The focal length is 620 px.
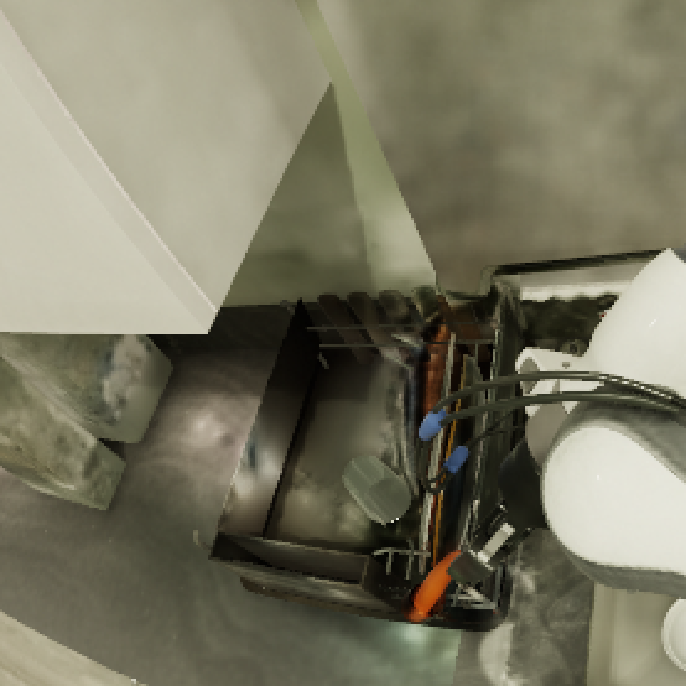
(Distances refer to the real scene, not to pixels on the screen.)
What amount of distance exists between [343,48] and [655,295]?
25.5 centimetres

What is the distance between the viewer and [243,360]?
1094mm

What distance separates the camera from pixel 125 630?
84.8 cm

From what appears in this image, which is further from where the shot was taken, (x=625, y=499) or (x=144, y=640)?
(x=144, y=640)

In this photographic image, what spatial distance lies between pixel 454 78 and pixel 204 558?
76.2 centimetres

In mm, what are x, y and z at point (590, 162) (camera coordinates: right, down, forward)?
(175, -124, 398)

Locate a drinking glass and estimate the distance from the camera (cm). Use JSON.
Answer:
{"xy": [385, 494], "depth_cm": 75.5}

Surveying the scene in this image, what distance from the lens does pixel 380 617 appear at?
0.711 meters

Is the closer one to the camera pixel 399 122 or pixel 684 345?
pixel 684 345

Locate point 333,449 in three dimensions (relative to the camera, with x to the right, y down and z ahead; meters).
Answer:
(-0.015, 0.157, 0.903)

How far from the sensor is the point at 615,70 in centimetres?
33.4

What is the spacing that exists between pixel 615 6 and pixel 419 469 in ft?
1.049

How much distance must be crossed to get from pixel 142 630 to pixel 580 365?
76.5cm

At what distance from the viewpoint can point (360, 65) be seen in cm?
38.3

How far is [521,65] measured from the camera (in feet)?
1.151

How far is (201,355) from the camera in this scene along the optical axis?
45.09 inches

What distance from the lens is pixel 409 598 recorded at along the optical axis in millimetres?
589

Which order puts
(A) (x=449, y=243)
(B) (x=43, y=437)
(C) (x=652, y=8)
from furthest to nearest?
(B) (x=43, y=437) > (A) (x=449, y=243) > (C) (x=652, y=8)

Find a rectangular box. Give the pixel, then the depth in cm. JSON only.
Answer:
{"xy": [82, 395], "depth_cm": 94.8}
